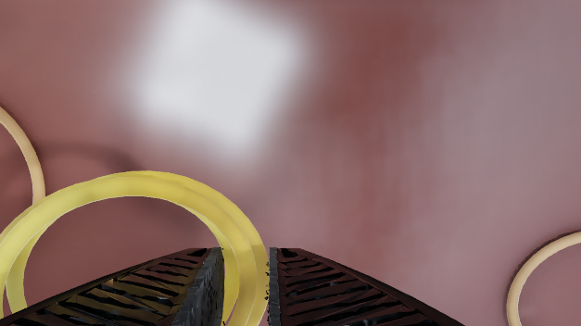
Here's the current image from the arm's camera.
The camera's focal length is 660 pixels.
(1) The surface at x=370, y=112 - right of the hand or not? Answer yes or no.
Solution: yes
(2) how far do the fingers have to go forward to get to the surface at x=529, y=68
Solution: 5.3 cm
(3) what's the forward distance to the surface at x=370, y=112 from the fingertips along the gripper's axis
Solution: 5.3 cm
(4) How big is the sideways gap from the hand to the surface at x=286, y=242, and which way?
Solution: 0.6 cm to the right
(5) Where do I need to move, side to side and up and down, to be pointing at the surface at x=529, y=68?
Solution: 6.4 cm to the right; 2.4 cm up
(6) From the tips of the fingers, how far forward along the approach axis is the surface at x=286, y=242?
Solution: 5.2 cm
